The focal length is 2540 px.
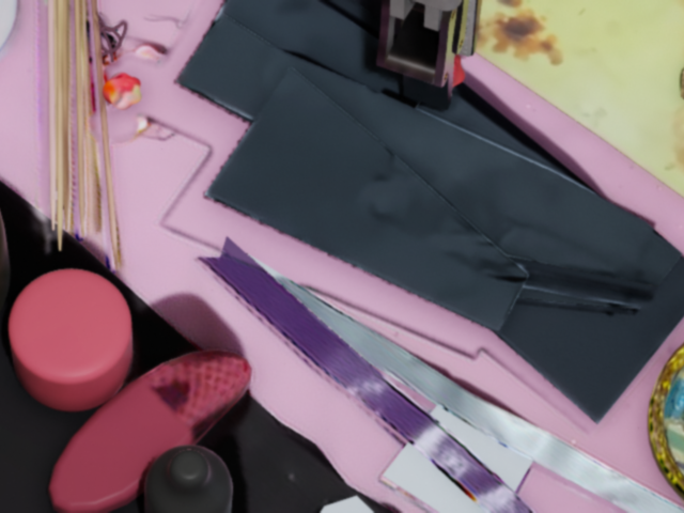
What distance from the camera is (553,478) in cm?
124.1

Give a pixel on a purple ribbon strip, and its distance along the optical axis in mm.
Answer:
(374, 387), 1249 mm

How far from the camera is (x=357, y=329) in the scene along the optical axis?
1.261m

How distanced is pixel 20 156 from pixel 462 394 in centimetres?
25.5

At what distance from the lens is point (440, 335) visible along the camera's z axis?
126.6 cm

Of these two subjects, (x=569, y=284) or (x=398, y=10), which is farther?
(x=569, y=284)

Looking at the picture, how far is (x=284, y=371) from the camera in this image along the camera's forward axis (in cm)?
125.3

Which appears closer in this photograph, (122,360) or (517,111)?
(122,360)

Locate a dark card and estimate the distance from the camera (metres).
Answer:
(223, 63), 1.287 metres

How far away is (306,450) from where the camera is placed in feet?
4.056

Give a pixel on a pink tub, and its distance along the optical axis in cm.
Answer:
[55, 333], 119.8 cm

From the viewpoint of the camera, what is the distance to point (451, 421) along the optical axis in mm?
1246

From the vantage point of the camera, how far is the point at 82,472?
47.55 inches

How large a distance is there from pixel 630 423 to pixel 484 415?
0.072 metres

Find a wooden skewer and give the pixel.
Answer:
[65,164]

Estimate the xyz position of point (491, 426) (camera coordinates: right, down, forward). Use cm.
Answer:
(7.3, 8.3, 124.5)

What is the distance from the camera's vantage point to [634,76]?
4.350ft

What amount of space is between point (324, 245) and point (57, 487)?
0.180m

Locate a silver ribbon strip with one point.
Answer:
(487,419)

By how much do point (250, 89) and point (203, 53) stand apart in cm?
3.0

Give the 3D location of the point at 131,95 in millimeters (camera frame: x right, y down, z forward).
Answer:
(-107, -82, 1292)

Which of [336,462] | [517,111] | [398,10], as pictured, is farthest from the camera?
[517,111]
